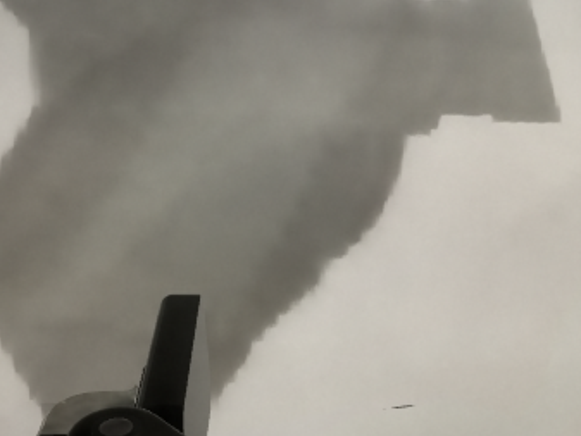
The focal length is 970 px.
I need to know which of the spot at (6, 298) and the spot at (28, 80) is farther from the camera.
The spot at (28, 80).
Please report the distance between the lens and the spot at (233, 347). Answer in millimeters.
295 millimeters.
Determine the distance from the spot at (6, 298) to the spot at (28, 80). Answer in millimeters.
95 millimeters.
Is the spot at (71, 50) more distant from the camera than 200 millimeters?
Yes.
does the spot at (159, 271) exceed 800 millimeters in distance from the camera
No.
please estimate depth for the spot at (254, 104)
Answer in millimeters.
352 millimeters.
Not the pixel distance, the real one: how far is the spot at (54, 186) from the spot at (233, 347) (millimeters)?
90 millimeters.
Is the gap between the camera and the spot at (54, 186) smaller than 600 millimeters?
Yes.
